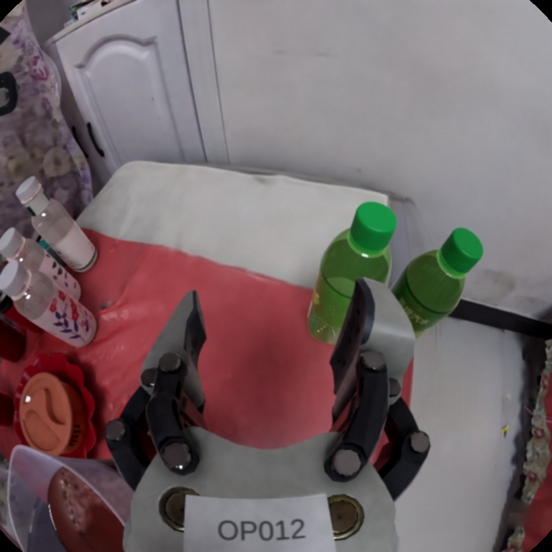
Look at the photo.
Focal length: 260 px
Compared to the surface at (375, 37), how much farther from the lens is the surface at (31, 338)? 49 mm
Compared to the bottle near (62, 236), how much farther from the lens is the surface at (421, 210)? 232 mm
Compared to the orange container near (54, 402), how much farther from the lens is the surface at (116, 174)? 316 mm
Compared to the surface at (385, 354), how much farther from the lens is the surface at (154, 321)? 267 mm
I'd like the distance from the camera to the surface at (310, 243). 418 mm
